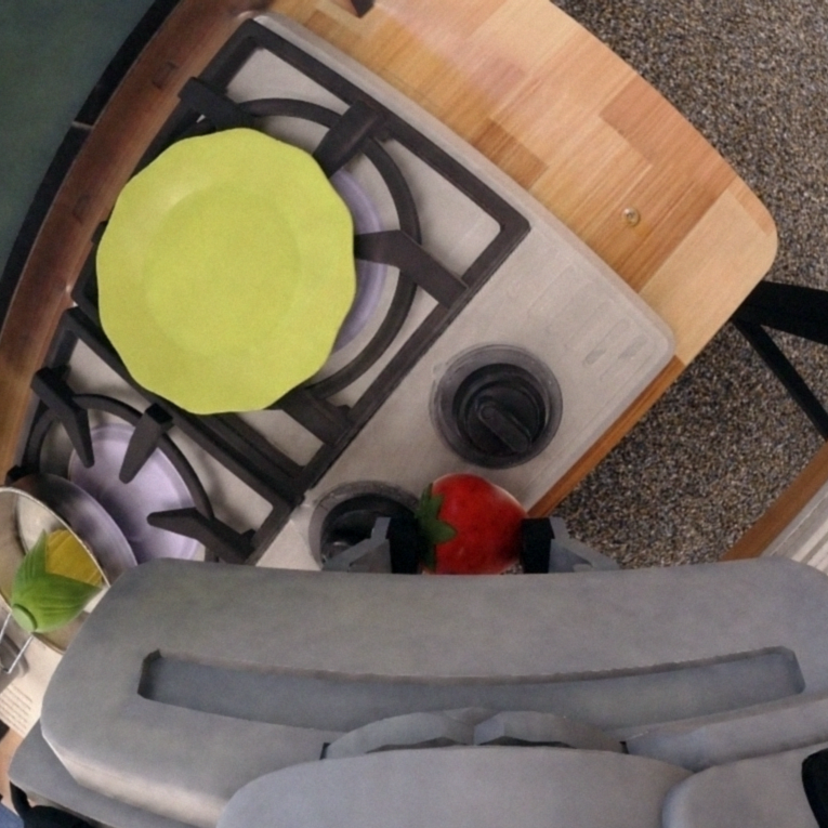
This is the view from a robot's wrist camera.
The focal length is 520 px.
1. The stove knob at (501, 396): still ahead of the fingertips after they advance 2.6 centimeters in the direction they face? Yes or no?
No.
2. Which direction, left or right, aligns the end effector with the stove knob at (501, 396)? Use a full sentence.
The side of the gripper that the stove knob at (501, 396) is on is the right.
